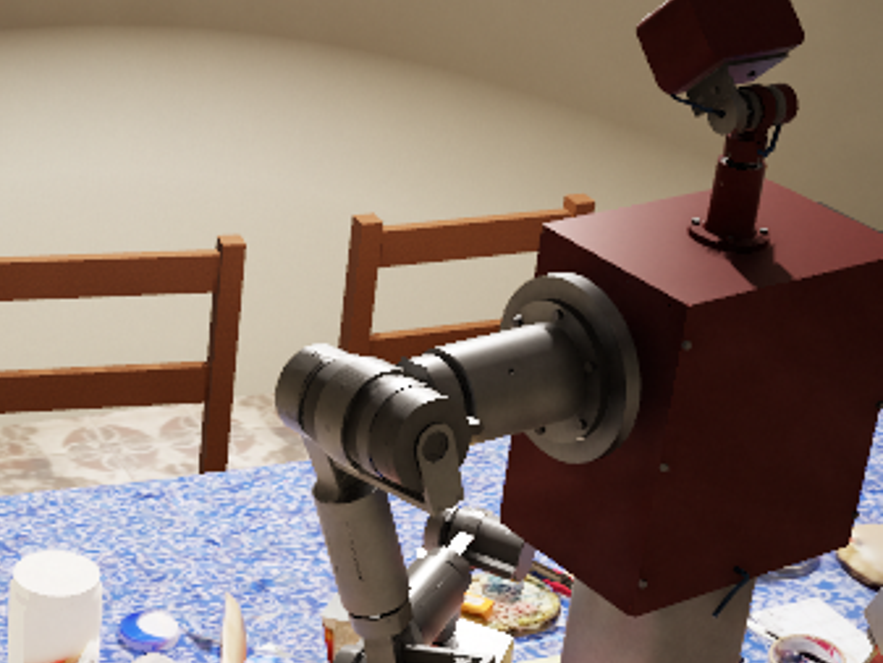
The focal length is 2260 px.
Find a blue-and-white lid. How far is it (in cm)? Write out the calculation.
Position in the image: (153, 632)
Endpoints: (117, 631), (178, 631)
Span in the image = 178 - 117 = 61 px
True span ≈ 7.1 cm
Distance = focal length * true span / span in the image = 2260 * 7.1 / 61 = 263.0 cm
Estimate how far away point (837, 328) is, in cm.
186.9
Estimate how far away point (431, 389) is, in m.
1.70
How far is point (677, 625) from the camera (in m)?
1.97
